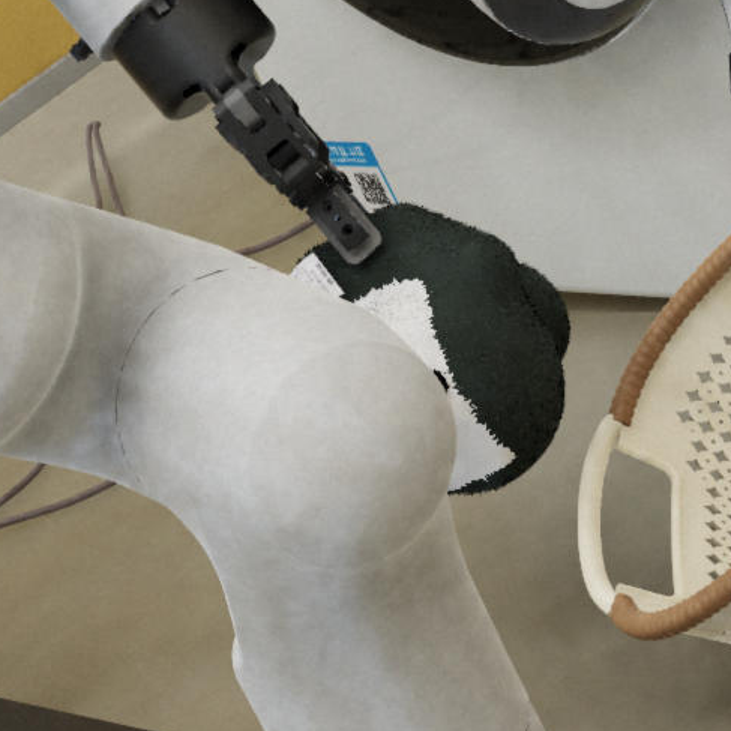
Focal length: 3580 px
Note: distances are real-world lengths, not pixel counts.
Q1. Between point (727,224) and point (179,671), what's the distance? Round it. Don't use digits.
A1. Forty-one centimetres

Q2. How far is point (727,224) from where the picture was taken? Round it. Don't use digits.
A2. Two hundred nine centimetres

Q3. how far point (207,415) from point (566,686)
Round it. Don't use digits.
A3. Fifty-one centimetres

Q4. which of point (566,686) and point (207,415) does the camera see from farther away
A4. Point (566,686)

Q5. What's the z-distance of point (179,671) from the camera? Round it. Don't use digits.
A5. Two hundred six centimetres

